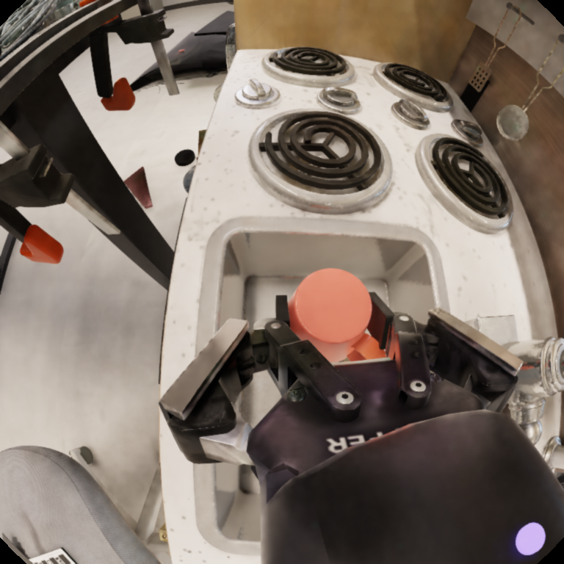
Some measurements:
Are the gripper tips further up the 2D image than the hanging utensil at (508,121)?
no

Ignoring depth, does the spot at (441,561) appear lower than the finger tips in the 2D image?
yes

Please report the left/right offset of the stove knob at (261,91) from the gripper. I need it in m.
left 0.048 m

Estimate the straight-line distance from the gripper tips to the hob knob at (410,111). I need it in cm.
26.3 cm

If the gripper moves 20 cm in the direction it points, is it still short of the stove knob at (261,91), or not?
no

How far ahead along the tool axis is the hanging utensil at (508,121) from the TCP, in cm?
6.6 cm

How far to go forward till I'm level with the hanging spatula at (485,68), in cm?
10.1 cm

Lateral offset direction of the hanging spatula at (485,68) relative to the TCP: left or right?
right

